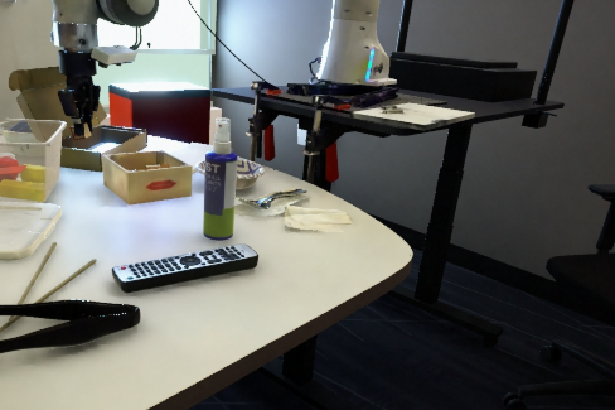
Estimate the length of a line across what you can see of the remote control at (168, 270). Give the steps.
Actual span ≈ 20.6 cm
Edge pixels: (114, 281), (258, 254)
Span in the image = √((258 - 114)² + (281 - 254)²) = 147 px
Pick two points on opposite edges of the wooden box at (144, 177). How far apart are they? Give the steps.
Actual span ≈ 18.3 cm
Edge pixels: (103, 181), (192, 173)
Span in the image = √((192 - 103)² + (181 - 173)²) = 89 px
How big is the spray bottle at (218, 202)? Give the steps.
Actual span ≈ 15.8 cm
Edge pixels: (217, 240), (222, 142)
Span in the image = √((222 - 217)² + (240 - 142)²) = 98 px
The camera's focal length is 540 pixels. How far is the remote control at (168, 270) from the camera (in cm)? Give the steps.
Distance from the camera = focal length · actual span / span in the image = 540 · 20.6 / 147 = 75.7 cm
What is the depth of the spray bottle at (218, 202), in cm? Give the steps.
Distance from the camera = focal length · actual span / span in the image = 540 · 15.8 / 98 = 87.1 cm
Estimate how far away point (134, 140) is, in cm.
130.6
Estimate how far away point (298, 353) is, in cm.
157.4
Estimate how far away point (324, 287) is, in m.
0.762
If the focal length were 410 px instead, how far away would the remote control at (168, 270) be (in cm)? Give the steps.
Distance from the camera = focal length · actual span / span in the image = 410 · 20.6 / 147 = 57.5 cm
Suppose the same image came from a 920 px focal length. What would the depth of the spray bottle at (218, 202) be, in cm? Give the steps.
Distance from the camera = focal length · actual span / span in the image = 920 · 15.8 / 98 = 148.3 cm
